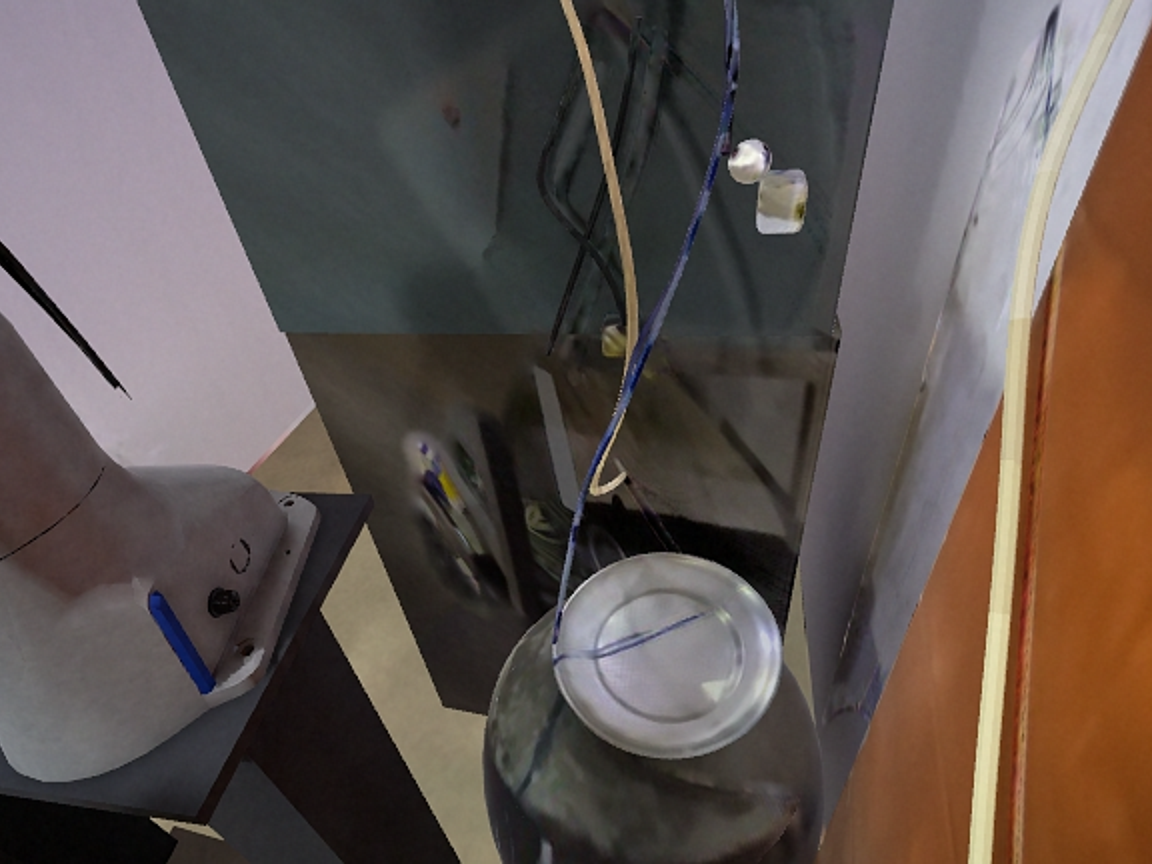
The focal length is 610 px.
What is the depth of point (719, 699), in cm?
56.4
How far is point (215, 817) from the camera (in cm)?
50.8
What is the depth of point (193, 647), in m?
0.34
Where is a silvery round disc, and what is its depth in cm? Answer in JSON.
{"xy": [625, 633], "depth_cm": 63.1}
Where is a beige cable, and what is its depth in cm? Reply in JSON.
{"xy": [1023, 265], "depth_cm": 22.9}
